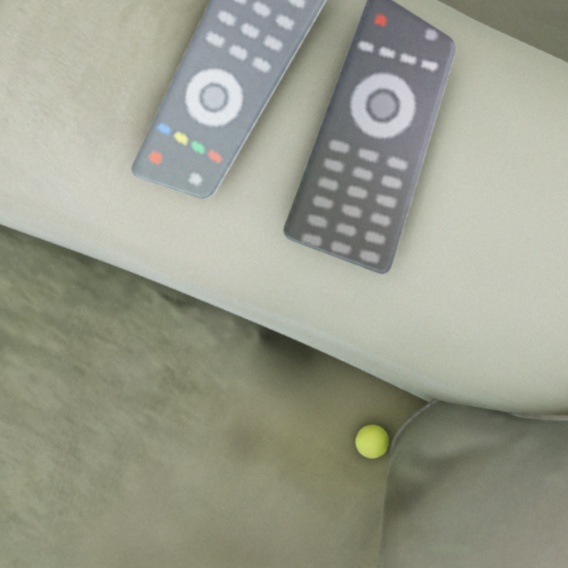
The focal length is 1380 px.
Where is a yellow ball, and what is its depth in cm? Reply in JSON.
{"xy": [370, 445], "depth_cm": 126.4}
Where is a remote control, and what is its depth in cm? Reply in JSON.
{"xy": [362, 228], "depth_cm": 99.1}
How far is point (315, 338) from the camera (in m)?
1.186
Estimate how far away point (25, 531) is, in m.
1.267
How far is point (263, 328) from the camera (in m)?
1.293
